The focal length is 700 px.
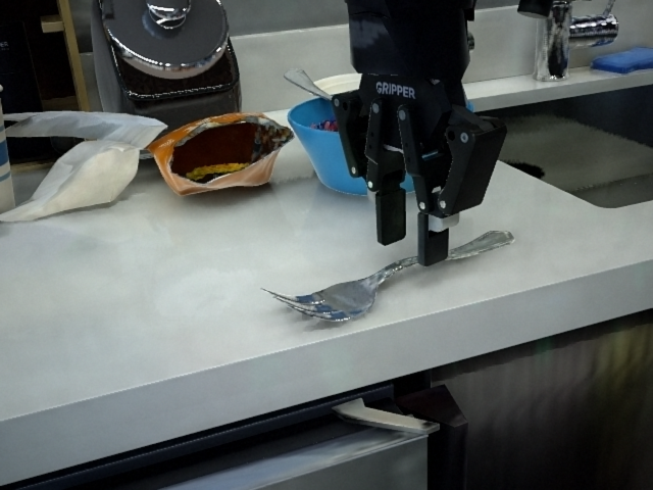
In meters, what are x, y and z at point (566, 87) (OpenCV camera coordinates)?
(0.347, -0.227, 1.017)

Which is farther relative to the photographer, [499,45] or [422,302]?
[499,45]

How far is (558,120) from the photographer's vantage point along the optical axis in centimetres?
104.0

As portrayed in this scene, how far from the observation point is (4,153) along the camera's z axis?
2.115 feet

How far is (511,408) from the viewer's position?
0.518m

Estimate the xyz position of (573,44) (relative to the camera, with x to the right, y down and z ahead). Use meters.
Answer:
(0.362, -0.293, 1.029)

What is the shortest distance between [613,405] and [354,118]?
308 millimetres

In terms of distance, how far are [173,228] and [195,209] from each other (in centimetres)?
4.3

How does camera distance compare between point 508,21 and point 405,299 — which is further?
point 508,21

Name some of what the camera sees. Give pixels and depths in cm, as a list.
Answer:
- white napkin (119, 136): 68.7 cm
- metal spoon (295, 77): 76.9 cm
- blue sponge (616, 64): 107.1 cm
- silver metal fork (341, 297): 46.6 cm
- orange snack bag (225, 148): 73.1 cm

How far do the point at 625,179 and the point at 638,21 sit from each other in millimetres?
252

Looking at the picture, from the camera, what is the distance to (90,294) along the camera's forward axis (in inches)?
19.62

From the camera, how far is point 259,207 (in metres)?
0.635

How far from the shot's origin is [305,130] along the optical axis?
2.031 ft

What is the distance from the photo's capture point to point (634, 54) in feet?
3.618

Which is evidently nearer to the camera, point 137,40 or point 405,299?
point 405,299

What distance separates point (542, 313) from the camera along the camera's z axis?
0.479 meters

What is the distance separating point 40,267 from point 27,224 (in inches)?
4.21
